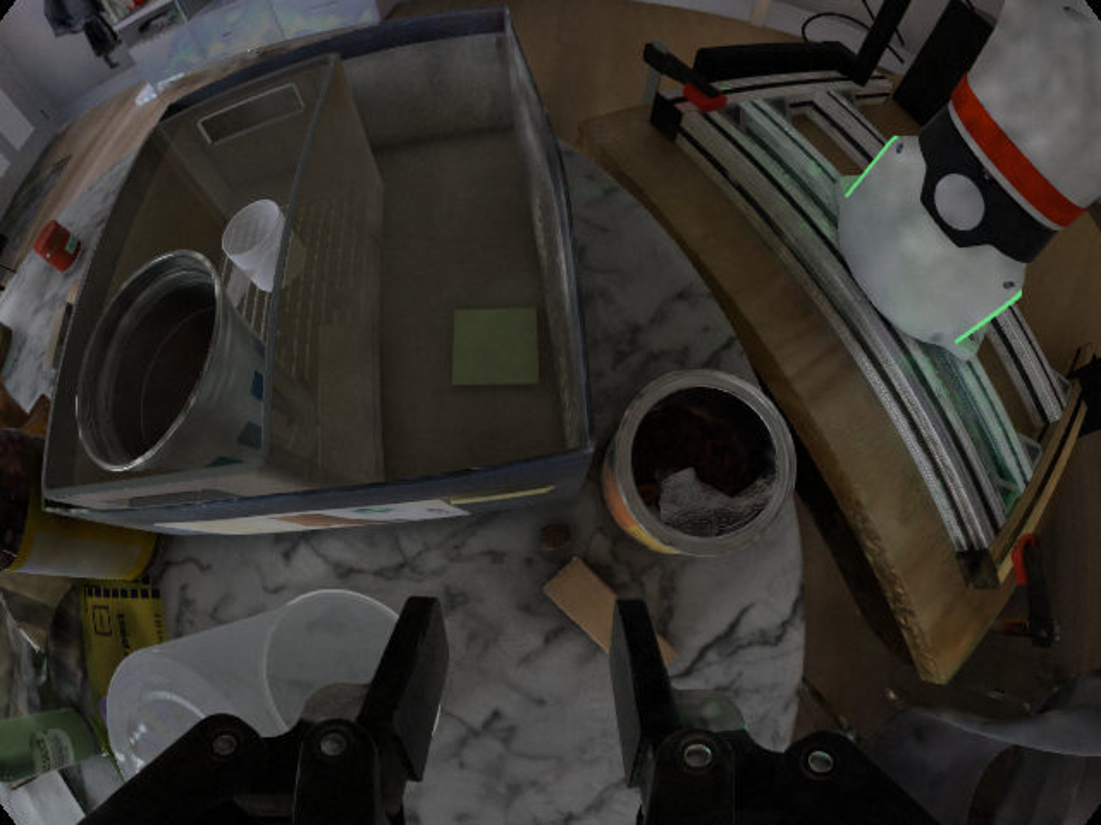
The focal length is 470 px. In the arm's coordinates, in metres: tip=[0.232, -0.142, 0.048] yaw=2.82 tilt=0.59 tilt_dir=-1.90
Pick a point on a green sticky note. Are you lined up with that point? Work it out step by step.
Green sticky note: at (484, 346)
Going straight down, the gripper lands at: (537, 585)
Gap right in the image ≈ -0.033 m
Gap up in the image ≈ 0.136 m
Image right, in the arm's axes = (cos(yaw), sin(yaw)) = (cos(2.82), sin(2.82)) = (-0.949, 0.316)
Image up, in the arm's axes = (-sin(yaw), cos(yaw)) = (-0.316, -0.949)
Move = gap right · image right + gap up · image up = -0.033 · (-0.949, 0.316) + 0.136 · (-0.316, -0.949) = (-0.012, -0.139) m
New position = tip + move = (0.232, -0.142) + (-0.012, -0.139) = (0.220, -0.281) m
Length of the move = √((-0.012)² + (-0.139)²) = 0.140 m
Lined up (within 0.02 m)? 0.140 ≥ 0.02, so no
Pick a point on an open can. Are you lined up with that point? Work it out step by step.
Open can: at (716, 488)
Going straight down, the gripper lands at: (537, 585)
Gap right in the image ≈ 0.095 m
Gap up in the image ≈ 0.048 m
Image right, in the arm's axes = (cos(yaw), sin(yaw)) = (cos(2.82), sin(2.82)) = (-0.949, 0.316)
Image up, in the arm's axes = (-sin(yaw), cos(yaw)) = (-0.316, -0.949)
Move = gap right · image right + gap up · image up = 0.095 · (-0.949, 0.316) + 0.048 · (-0.316, -0.949) = (-0.105, -0.016) m
New position = tip + move = (0.232, -0.142) + (-0.105, -0.016) = (0.127, -0.158) m
Length of the move = √((-0.105)² + (-0.016)²) = 0.106 m
Lined up (within 0.02 m)? 0.106 ≥ 0.02, so no
